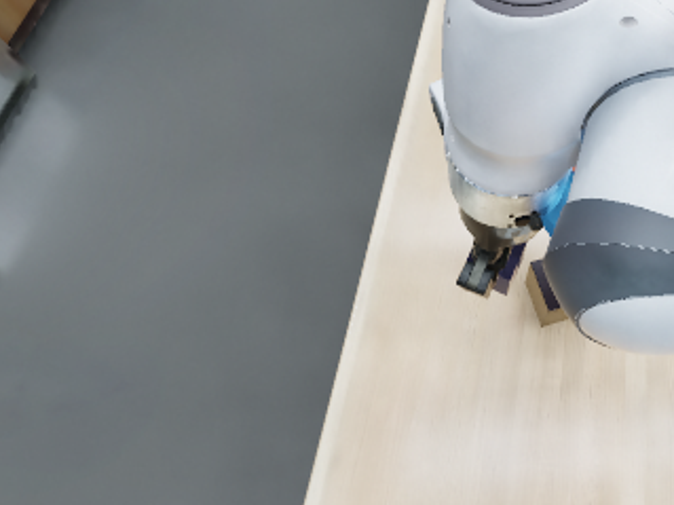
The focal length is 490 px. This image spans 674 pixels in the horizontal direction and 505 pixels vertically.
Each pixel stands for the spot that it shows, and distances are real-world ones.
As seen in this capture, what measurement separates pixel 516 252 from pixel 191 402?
1.510 meters

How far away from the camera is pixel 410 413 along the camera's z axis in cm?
58.1

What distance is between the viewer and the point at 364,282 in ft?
2.203

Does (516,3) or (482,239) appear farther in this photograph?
(482,239)

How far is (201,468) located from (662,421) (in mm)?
1471

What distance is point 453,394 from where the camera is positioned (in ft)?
1.887

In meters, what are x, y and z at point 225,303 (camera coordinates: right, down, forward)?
(-0.335, 0.183, 1.890)

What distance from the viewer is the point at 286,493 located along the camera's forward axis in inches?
60.89

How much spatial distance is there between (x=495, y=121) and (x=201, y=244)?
6.106ft

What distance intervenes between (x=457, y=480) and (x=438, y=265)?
0.273 m

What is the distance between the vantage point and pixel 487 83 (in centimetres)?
22.0

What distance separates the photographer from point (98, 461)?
1.763 m

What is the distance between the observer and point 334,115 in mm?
2140

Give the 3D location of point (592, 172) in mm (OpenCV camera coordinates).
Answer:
(120, -38, 205)

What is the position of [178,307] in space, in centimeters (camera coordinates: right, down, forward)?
(-49.0, 19.9, 193.2)

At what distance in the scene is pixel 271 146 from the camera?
2147 millimetres

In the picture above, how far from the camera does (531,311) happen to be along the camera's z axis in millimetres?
589

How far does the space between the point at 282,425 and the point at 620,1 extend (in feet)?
5.318
